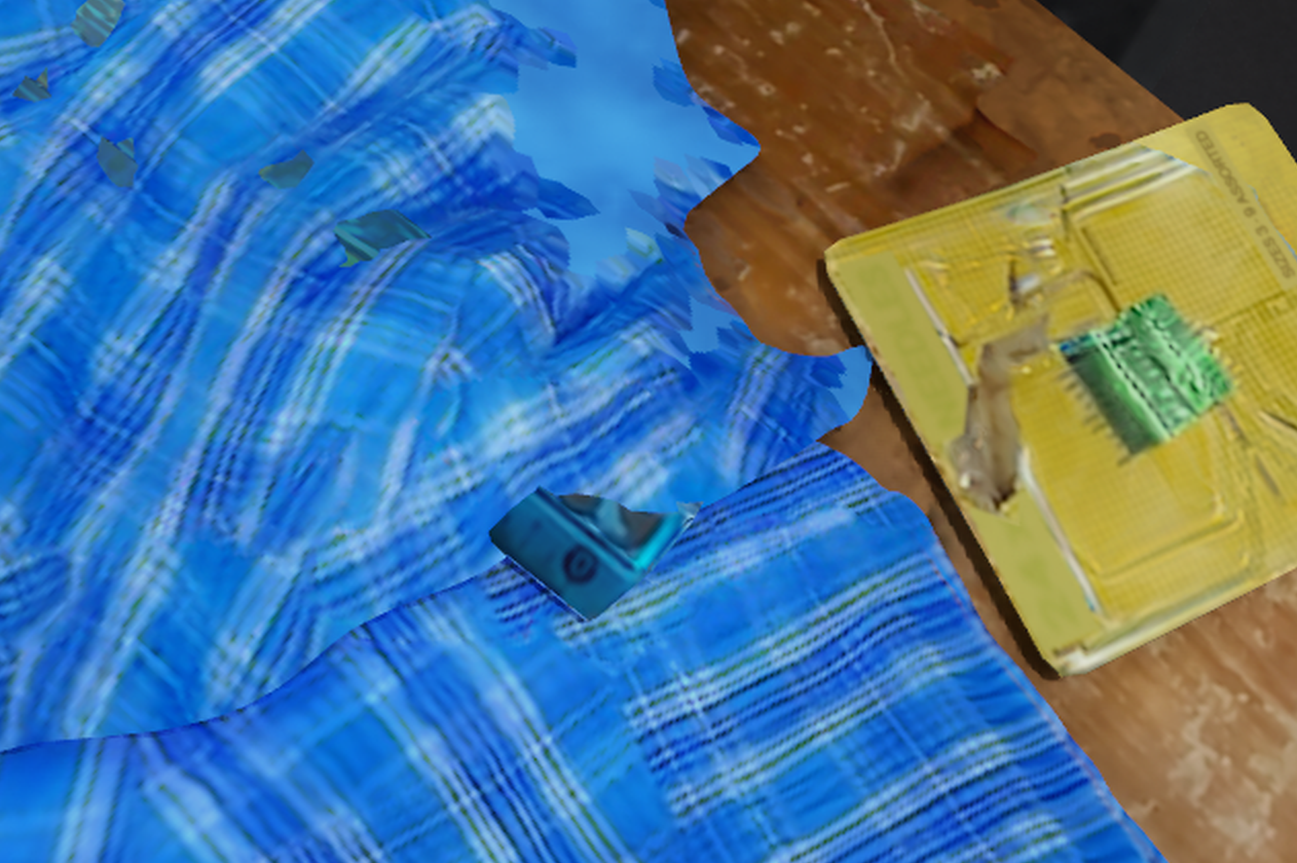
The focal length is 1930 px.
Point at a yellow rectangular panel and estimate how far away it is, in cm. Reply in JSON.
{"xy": [1135, 432], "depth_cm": 40.2}
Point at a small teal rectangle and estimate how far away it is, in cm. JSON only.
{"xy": [562, 531], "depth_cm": 35.2}
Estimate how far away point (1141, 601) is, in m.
0.380
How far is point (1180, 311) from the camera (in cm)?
42.2
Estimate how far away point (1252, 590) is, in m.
0.397
